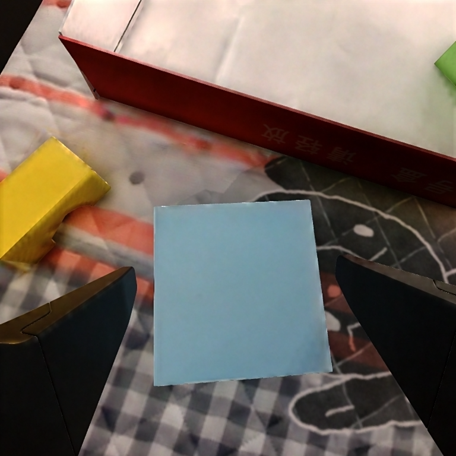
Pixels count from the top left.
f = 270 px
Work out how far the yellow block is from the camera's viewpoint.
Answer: 12.9 centimetres
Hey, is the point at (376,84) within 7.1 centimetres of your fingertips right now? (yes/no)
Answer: no
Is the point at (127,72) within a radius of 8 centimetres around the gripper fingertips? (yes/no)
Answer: no
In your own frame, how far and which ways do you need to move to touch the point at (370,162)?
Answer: right 7.7 centimetres, up 3.8 centimetres, forward 5.0 centimetres
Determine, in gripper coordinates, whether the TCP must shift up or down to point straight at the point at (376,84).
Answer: up
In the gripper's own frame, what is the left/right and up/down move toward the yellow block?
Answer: left 10.0 centimetres, up 1.5 centimetres
